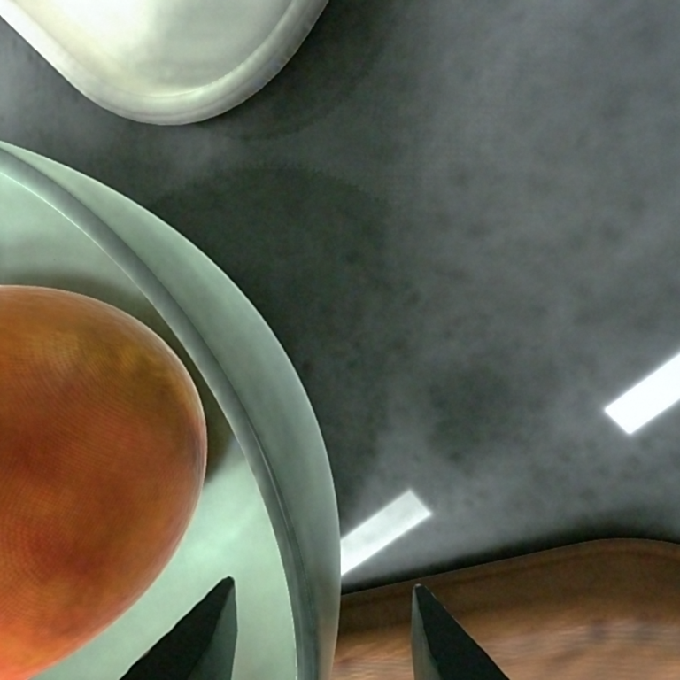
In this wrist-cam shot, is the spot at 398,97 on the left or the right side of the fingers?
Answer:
The spot at 398,97? right.
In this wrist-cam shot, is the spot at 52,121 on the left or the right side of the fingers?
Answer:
The spot at 52,121? left.
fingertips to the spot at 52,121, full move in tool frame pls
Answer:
The gripper should go 6.9 cm to the left, 7.9 cm up and 7.6 cm forward.
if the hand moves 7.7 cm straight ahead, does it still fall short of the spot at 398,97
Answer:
no
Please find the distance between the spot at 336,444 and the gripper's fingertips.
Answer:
Close to 4.7 cm.
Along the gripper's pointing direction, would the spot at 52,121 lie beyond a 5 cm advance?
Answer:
yes
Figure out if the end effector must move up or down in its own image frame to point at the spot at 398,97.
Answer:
Up in the wrist-cam view.
